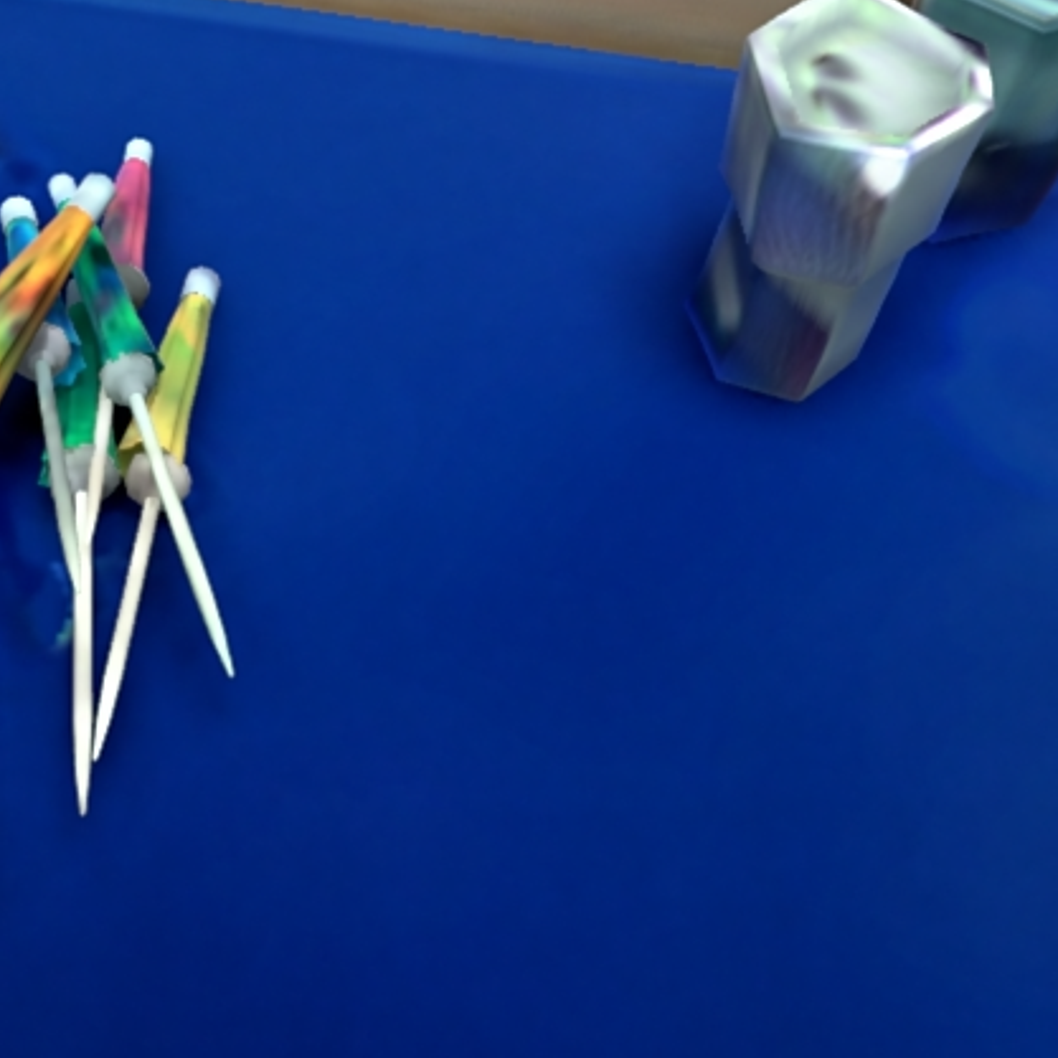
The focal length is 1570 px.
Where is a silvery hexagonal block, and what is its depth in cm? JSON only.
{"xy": [823, 254], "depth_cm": 23.8}
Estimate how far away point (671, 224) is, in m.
0.298
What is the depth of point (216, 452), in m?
0.233
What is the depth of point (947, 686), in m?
0.223
